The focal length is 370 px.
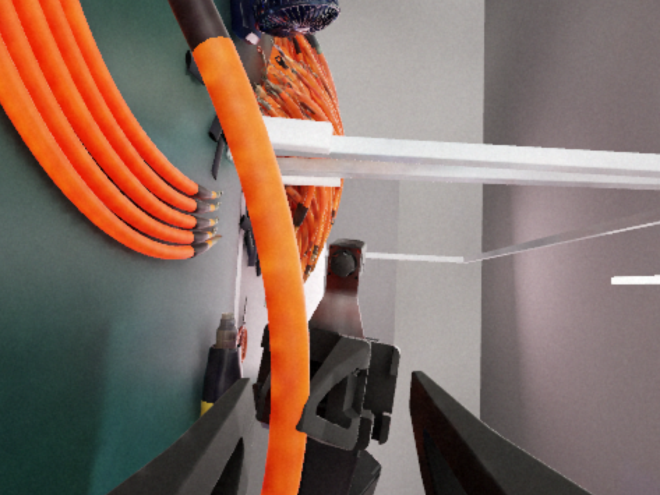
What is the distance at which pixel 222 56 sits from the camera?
155 millimetres

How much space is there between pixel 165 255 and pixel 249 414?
409 millimetres

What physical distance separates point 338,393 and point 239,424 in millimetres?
155

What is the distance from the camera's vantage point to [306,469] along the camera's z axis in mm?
387

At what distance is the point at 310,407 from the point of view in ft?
0.600

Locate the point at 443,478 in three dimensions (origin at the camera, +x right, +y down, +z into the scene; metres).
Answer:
(0.027, 0.054, 0.087)

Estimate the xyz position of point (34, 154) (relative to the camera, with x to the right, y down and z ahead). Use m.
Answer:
(-0.222, -0.070, 0.284)

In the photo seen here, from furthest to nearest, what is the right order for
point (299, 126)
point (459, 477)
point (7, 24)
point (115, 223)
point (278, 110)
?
point (278, 110)
point (299, 126)
point (115, 223)
point (7, 24)
point (459, 477)

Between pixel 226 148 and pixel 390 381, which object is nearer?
pixel 390 381

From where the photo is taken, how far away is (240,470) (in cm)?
9.0

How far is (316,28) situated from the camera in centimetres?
72.7

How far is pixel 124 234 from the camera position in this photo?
0.379 metres

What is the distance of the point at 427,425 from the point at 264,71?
3.051 ft

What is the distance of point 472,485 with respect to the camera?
0.064m

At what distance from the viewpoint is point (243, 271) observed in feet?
2.784

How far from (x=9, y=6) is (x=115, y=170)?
14.4 centimetres

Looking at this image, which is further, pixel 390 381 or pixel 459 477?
pixel 390 381
